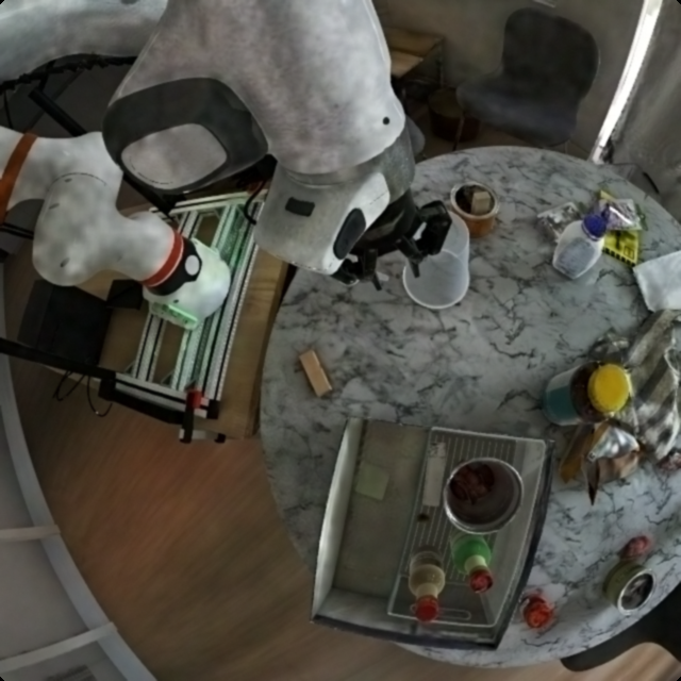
Straight-line distance, the yellow lidded jar at pixel column 565, row 389 to point column 631, row 332? Spell it out.
Answer: Two hundred fifty millimetres
Between the rectangular block at pixel column 324, row 388 and the yellow lidded jar at pixel column 565, row 389, which is at greater depth?
Answer: The rectangular block
Looking at this photo, what's the depth of the pouch at pixel column 619, row 214? Spell it out.
Answer: Four hundred thirty-seven millimetres
What's the camera depth reading for point column 592, row 176? Spell it out.
Answer: Five hundred seven millimetres
